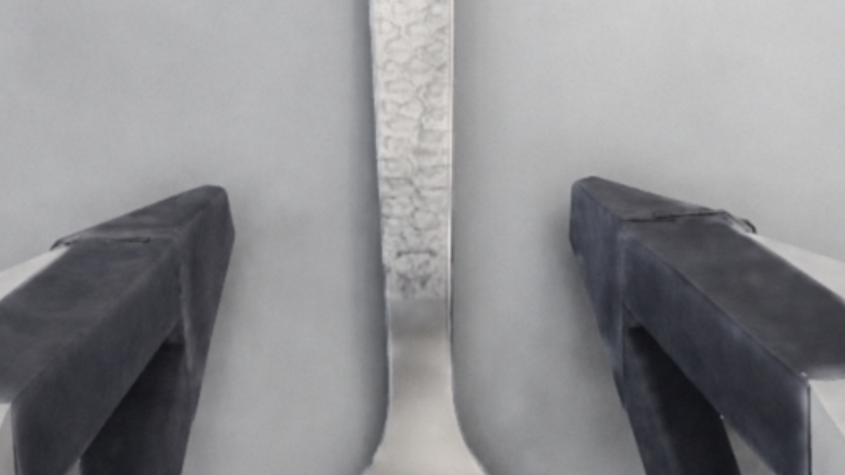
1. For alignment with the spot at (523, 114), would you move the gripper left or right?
Right
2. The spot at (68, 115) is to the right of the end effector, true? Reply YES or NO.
NO
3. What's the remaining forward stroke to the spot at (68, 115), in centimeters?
1.5 cm
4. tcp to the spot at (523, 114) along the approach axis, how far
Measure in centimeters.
1.2 cm
